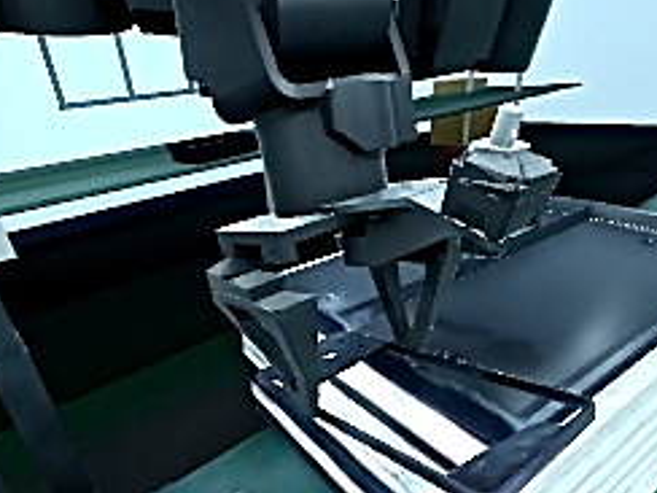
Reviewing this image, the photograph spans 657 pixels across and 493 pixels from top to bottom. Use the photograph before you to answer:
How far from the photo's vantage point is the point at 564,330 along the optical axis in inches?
15.73

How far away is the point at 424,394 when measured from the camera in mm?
316

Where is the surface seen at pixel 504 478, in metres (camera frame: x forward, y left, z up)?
(0.151, -0.062, -0.084)

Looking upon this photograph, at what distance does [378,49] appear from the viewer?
217 mm

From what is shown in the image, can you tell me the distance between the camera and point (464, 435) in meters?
0.29

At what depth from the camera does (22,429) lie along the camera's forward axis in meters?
0.50

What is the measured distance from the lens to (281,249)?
0.18 m

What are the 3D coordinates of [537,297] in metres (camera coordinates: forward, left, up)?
(0.460, -0.206, -0.059)

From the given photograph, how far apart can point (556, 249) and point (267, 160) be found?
1.558ft

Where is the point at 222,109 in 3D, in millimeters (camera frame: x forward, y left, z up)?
(215, 50, 58)

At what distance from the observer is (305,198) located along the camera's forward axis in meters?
0.20

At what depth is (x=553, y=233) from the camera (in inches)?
24.15

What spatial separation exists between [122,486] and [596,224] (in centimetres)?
149.3

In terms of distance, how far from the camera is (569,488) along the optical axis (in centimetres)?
29.9
